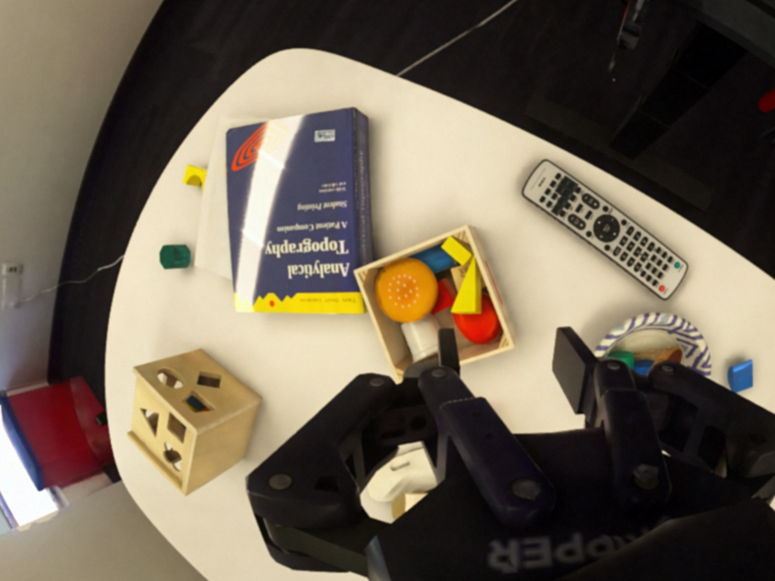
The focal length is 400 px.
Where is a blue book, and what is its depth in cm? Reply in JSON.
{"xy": [281, 163], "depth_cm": 46.3}
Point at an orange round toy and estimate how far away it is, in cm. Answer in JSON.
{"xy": [405, 283], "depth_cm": 41.7}
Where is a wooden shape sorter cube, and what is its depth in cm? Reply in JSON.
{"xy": [228, 431], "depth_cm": 46.6}
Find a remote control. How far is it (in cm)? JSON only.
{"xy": [574, 212], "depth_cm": 40.3}
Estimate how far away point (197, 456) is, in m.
0.411
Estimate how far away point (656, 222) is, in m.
0.397
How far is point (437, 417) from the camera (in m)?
0.099
